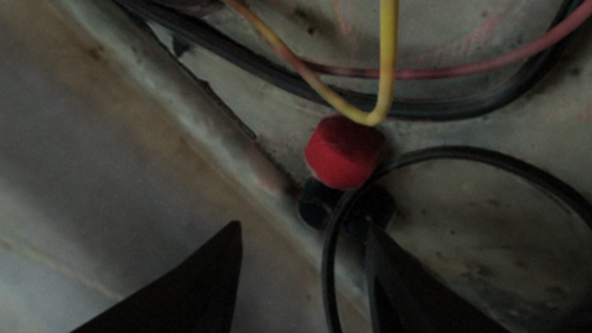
Q: Does the extended centerline of the gripper come within 10mm of the red knob at pixel (x=337, y=139)? Write 1 for yes and 0 for no.
A: 0
Q: Along the gripper's pointing direction, how far is the fingertip plane from the red knob at pixel (x=337, y=139)? Tell me briefly.
A: Roughly 25mm ahead of the tips.
